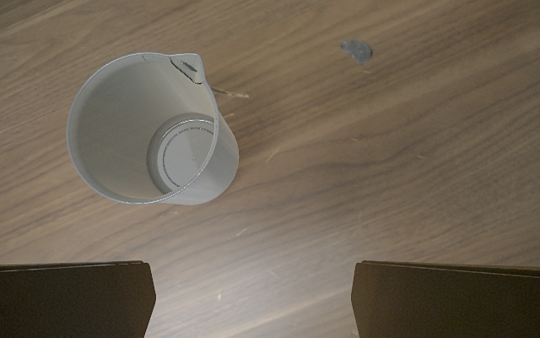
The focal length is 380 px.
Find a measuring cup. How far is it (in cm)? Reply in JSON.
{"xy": [167, 136], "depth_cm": 27.9}
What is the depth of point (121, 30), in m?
0.30
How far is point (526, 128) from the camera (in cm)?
26.3
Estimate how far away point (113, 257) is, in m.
0.27
